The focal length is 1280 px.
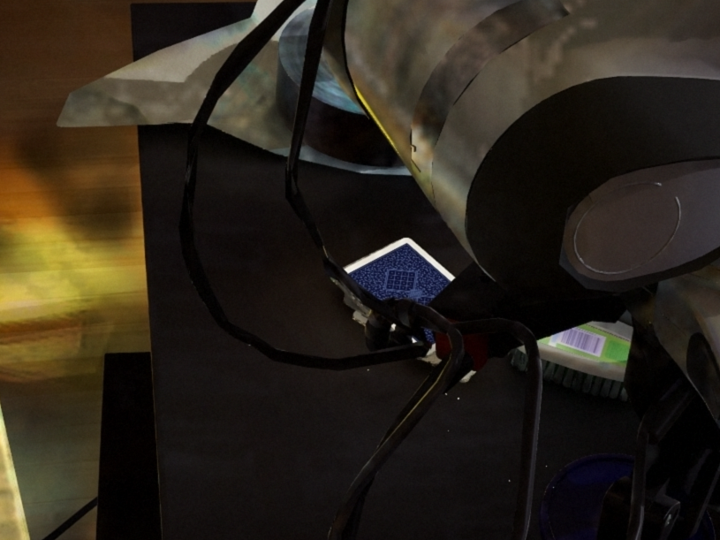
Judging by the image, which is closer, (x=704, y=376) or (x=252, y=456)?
(x=704, y=376)

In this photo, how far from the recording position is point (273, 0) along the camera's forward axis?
104.5 centimetres

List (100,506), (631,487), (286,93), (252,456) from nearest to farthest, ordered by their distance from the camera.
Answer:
(631,487)
(252,456)
(286,93)
(100,506)

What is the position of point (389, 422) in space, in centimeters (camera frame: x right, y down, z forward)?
(1.8, 9.2, 77.3)

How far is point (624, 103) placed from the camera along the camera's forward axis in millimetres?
385

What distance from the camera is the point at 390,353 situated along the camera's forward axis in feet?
1.668

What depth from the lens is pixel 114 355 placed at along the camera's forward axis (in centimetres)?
118.4

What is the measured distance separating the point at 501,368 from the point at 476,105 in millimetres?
428

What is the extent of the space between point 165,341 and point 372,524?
182mm

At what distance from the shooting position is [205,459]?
2.435 ft

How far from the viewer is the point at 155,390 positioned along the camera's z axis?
0.775m

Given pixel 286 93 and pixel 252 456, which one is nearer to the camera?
pixel 252 456

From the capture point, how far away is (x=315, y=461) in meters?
0.748

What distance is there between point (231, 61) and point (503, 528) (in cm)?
38.6

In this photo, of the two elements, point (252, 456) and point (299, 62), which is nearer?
point (252, 456)

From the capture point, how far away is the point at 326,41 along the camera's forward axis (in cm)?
50.2

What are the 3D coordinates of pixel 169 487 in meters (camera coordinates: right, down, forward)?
(-0.108, 0.123, 0.726)

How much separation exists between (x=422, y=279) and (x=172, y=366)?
171 millimetres

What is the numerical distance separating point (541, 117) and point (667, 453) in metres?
0.215

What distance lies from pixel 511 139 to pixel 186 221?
137mm

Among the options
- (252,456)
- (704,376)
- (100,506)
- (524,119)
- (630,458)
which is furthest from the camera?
(100,506)

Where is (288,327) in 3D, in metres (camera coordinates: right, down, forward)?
(-0.046, 0.037, 0.821)

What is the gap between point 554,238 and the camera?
0.397 m
